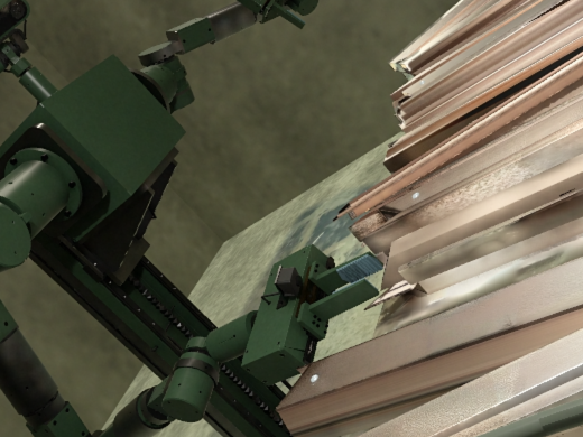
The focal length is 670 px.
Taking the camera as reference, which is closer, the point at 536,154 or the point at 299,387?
the point at 536,154

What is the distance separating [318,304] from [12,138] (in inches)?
25.34

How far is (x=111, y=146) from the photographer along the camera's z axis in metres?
1.11

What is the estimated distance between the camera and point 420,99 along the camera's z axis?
93.8cm

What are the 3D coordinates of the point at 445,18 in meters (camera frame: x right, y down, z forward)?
(0.294, -0.382, 1.278)

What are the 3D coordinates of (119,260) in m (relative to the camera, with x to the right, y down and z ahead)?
(-0.325, 0.079, 1.247)

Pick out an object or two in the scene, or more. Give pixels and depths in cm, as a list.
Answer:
- metal profile (565, 223): 54.9 cm

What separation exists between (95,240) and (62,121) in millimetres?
272

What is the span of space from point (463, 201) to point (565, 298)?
6.84 inches

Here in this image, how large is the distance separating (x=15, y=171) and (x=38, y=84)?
8.88 inches

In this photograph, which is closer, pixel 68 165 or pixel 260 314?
pixel 260 314

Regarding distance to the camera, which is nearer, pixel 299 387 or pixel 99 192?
pixel 299 387

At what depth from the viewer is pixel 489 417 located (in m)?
0.41

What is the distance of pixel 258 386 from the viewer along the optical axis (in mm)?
1499

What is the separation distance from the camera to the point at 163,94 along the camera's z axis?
4.300 ft

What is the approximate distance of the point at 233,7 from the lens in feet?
5.07

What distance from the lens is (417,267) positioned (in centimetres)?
63.5

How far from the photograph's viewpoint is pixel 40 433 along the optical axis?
0.98 meters
